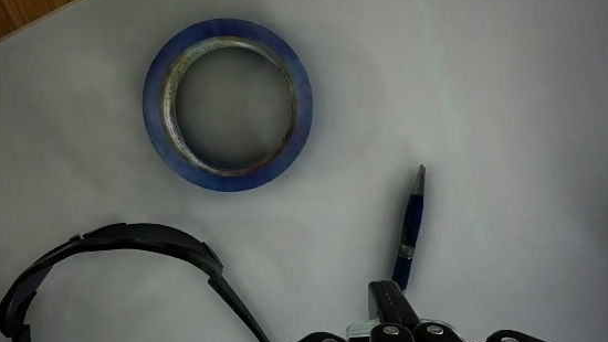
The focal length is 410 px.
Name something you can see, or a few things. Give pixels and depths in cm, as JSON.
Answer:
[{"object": "blue tape roll", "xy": [156, 117], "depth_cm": 22.8}, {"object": "blue pen", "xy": [412, 214], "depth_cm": 25.8}, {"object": "black sunglasses", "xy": [137, 234], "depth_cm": 23.1}]

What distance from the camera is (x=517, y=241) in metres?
0.275

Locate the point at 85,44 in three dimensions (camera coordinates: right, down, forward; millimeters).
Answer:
(-131, -76, 244)

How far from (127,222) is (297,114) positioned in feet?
0.432

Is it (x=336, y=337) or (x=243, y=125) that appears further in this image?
(x=243, y=125)

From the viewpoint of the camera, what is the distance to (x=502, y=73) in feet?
0.843

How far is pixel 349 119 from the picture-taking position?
258mm

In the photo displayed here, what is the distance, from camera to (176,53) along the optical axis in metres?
0.223

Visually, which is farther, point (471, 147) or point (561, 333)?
point (561, 333)

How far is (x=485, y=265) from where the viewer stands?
0.909 feet

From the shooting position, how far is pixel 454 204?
0.884 feet

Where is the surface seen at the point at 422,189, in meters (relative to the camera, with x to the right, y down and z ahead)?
(0.073, 0.011, 0.257)

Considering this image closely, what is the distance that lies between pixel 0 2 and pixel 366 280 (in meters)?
1.035

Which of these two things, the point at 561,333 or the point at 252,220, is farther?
the point at 561,333

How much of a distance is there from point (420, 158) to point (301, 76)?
94 millimetres

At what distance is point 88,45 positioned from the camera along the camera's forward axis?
0.800 ft

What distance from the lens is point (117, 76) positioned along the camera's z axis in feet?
0.812
